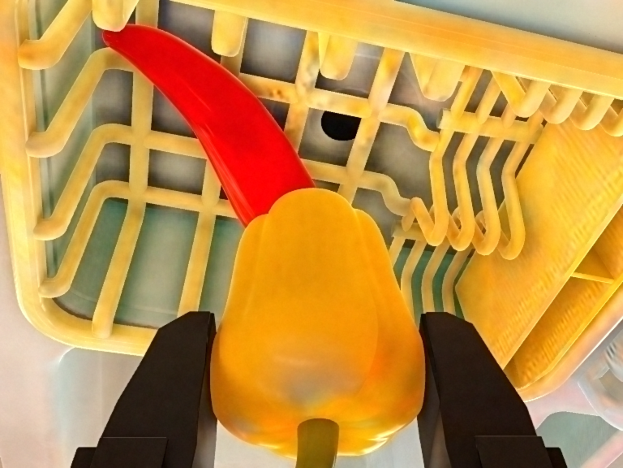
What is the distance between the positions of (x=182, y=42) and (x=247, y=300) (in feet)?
0.262

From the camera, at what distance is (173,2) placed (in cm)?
19.6

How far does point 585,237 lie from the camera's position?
0.179 metres

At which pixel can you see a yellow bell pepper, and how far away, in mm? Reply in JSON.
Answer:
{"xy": [296, 361], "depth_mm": 121}

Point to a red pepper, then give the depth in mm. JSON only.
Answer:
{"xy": [207, 88], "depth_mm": 182}

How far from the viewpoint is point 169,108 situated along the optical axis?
8.69 inches

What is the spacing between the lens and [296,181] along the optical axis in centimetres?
20.5

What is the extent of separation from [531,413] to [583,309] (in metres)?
0.067

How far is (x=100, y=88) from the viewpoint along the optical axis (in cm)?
21.5

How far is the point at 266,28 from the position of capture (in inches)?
7.90

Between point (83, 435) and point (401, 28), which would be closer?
point (401, 28)

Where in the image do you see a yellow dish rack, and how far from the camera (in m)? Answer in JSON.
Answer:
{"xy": [568, 214], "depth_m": 0.187}

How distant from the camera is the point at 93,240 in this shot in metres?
0.232

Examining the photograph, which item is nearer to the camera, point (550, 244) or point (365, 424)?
point (365, 424)

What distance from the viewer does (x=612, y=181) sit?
0.170 metres

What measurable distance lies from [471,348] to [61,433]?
0.208 metres

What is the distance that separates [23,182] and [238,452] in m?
0.269

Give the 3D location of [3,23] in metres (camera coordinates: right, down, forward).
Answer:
(-0.065, -0.044, 0.136)

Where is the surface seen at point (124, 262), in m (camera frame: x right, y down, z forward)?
(-0.065, 0.010, 0.223)

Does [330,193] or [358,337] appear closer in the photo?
[358,337]
